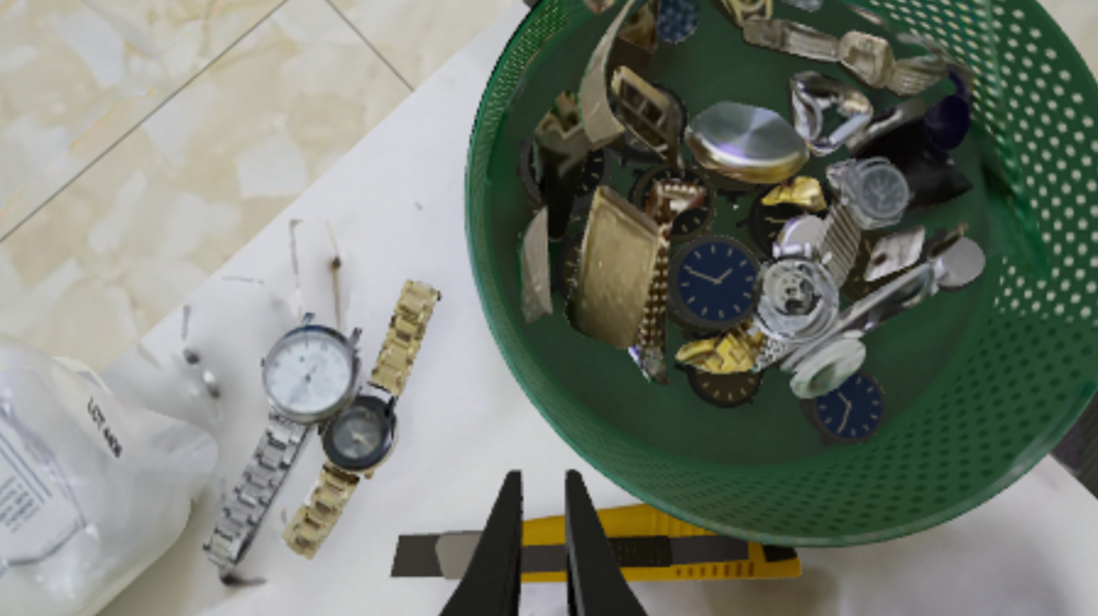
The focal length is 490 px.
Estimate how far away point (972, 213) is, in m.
0.218
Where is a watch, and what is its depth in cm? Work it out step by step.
Pixel: (707, 265)
Opposite edges: (703, 327), (719, 235)
Span in pixels = √((719 - 703)² + (327 - 235)²) = 93 px
Actual span ≈ 3.8 cm
Distance = focal length × actual span / span in pixels = 490 × 3.8 / 93 = 20.0 cm
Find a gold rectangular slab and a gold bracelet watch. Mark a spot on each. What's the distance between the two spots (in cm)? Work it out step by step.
Gold rectangular slab: pixel (607, 299), depth ≈ 17.4 cm
Gold bracelet watch: pixel (348, 438), depth ≈ 20.2 cm
Offset across the image ≈ 12.1 cm
Depth offset = 20.2 - 17.4 = 2.8 cm
Distance = √(offset across the image² + depth offset²) = √(12.1² + 2.8²) = 12.4 cm
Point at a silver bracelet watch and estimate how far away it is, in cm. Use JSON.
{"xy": [299, 382], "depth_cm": 19.6}
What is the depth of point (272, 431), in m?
0.203
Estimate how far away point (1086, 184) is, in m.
0.177
